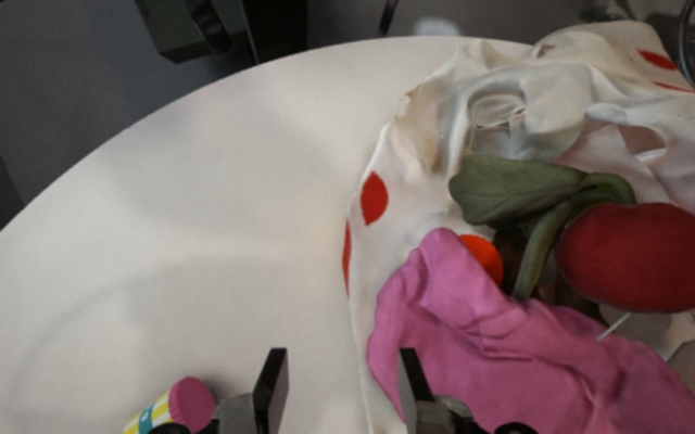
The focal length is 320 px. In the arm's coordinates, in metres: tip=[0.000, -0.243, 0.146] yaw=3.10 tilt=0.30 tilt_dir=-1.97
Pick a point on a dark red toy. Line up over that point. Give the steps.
Dark red toy: pixel (645, 258)
Where the gripper would land: (329, 306)
Offset right in the image ≈ 0.156 m
Offset up in the image ≈ 0.048 m
Image right, in the arm's axes = (cos(yaw), sin(yaw)) = (cos(3.10), sin(3.10)) = (-0.999, 0.042)
Image up, in the arm's axes = (-sin(yaw), cos(yaw)) = (-0.042, -0.999)
Move = offset right · image right + offset up · image up = 0.156 · (-0.999, 0.042) + 0.048 · (-0.042, -0.999) = (-0.158, -0.041) m
Goal = tip + move = (0.000, -0.243) + (-0.158, -0.041) = (-0.158, -0.284) m
Distance to move = √((-0.158)² + (-0.041)²) = 0.163 m
Lined up before moving (within 0.02 m)? 0.163 ≥ 0.02, so no
